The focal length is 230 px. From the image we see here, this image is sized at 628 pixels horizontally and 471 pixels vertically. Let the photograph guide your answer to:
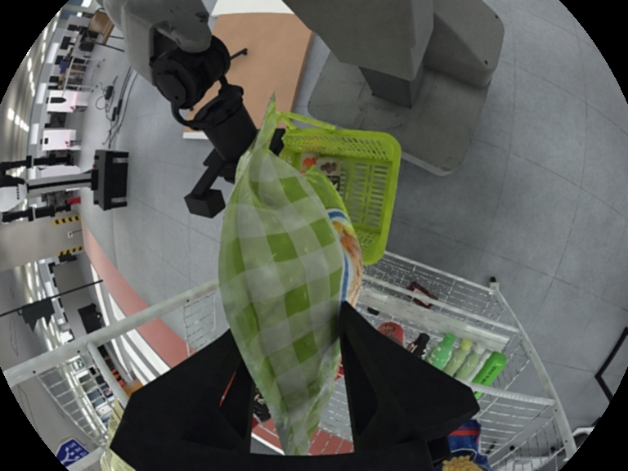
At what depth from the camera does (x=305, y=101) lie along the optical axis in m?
0.922

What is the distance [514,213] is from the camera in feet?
2.133

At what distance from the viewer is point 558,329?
22.89 inches

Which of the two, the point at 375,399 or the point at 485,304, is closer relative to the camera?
the point at 375,399

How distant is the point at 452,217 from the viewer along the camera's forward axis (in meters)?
0.766

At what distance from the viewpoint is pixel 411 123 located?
0.554 m

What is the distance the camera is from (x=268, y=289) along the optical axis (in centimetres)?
7.3

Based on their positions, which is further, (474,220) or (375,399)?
(474,220)

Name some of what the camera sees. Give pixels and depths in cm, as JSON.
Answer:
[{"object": "green checkered snack bag", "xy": [298, 296], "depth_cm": 8.1}, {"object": "green basket", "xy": [387, 145], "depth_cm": 41.7}, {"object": "snack rack", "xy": [198, 293], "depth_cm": 34.6}]

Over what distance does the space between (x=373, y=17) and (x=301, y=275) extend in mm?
318

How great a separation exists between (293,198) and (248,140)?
7.60 inches

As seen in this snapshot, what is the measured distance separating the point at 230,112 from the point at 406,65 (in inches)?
11.50

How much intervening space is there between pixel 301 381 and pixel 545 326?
121.5 centimetres

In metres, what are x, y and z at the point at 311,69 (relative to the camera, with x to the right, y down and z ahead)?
(-0.013, -0.749, 0.878)

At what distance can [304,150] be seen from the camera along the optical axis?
0.616 m

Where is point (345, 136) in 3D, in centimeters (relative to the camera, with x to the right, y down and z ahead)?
(6.0, -18.9, 42.0)

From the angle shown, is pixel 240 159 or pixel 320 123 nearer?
pixel 240 159

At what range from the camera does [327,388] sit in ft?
0.330
